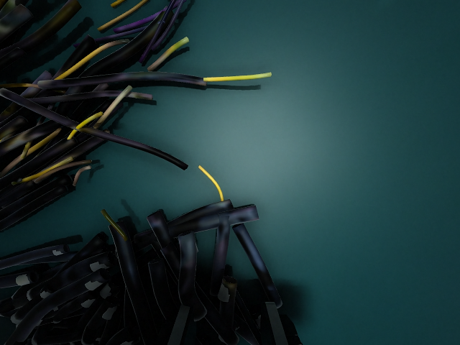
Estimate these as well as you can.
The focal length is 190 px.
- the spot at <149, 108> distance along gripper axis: 1 in
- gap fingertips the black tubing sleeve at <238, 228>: 2 in
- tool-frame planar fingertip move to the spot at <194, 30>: left by 1 in; up by 6 in
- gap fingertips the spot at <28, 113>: 6 in
